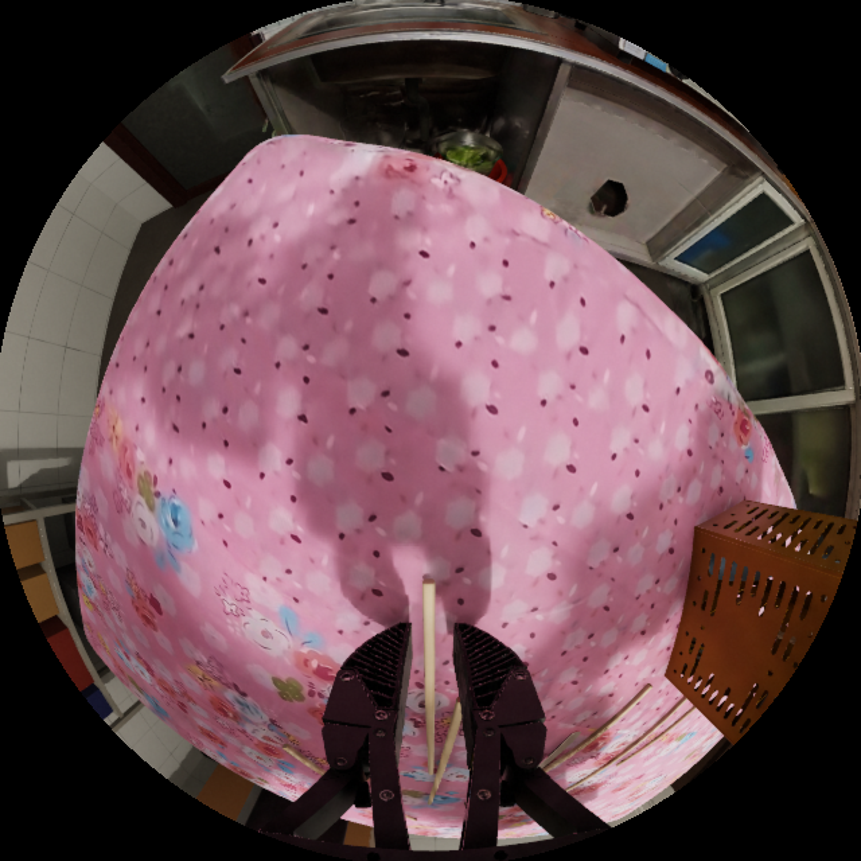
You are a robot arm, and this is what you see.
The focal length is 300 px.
Input: In tool terms, how much left/right and up/down until the tool tip points at the chopstick at [441, 767]?
Output: Right: 0.8 centimetres, down: 17.0 centimetres
Input: In tool terms, how much left/right and up/down until the tool tip points at the spot at pixel [645, 467]?
Output: Right: 12.7 centimetres, up: 8.9 centimetres
Input: In tool terms, how much left/right and up/down until the tool tip points at the spot at pixel [297, 604]?
Output: Left: 7.9 centimetres, up: 0.8 centimetres
Input: How far is the spot at pixel [684, 583] from the end of the gripper fingers?
Output: 18.7 centimetres
Input: Would a 2.7 centimetres advance of the TCP along its approach vector fall short of the spot at pixel [645, 467]?
Output: Nope
